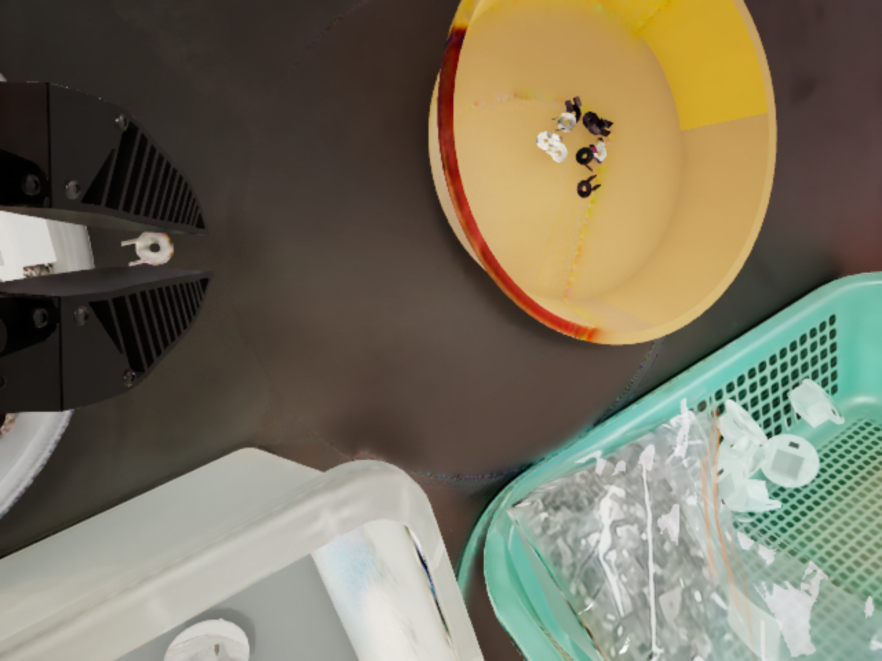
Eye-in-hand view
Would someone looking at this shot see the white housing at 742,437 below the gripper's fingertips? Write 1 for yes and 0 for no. 1
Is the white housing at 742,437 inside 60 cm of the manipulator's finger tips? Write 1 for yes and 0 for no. 1
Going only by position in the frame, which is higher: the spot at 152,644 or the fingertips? The fingertips
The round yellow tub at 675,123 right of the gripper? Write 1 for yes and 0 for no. 1
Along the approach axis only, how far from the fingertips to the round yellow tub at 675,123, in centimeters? Approx. 22.7 cm
